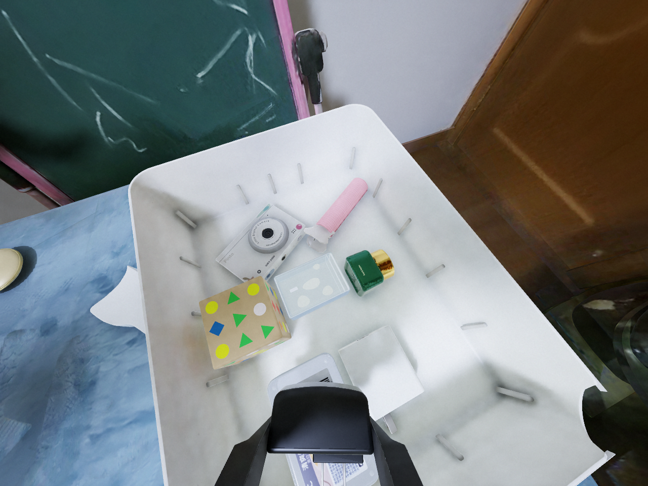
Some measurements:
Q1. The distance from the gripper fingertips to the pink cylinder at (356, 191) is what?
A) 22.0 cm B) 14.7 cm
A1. A

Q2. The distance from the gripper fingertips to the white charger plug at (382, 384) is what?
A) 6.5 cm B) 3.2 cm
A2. A

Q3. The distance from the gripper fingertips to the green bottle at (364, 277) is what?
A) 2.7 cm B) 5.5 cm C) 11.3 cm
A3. C

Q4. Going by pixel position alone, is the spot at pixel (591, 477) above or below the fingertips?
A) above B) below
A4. B

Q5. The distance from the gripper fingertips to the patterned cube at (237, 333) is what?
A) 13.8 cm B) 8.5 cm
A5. B

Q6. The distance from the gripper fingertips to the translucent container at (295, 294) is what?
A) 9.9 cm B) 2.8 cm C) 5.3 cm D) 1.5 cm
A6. A

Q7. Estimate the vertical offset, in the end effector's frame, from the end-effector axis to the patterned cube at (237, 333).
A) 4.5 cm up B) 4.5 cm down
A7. A

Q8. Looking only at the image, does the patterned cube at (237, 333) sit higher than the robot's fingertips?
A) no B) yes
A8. B

